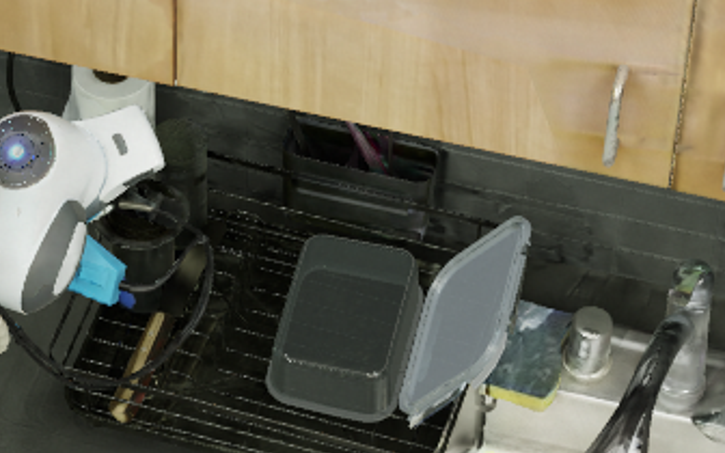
**What's the camera's distance to the grey lid at pixel x=480, y=307?**
About 423 cm.

**Is the cutlery holder at pixel x=357, y=206 less than 600 cm from the camera?**
Yes.

**Work out how far point x=646, y=11 is from the camera's viewpoint.**
About 369 cm.

**For this image, is point x=197, y=216 less than 1000 cm away from the camera?**
Yes.

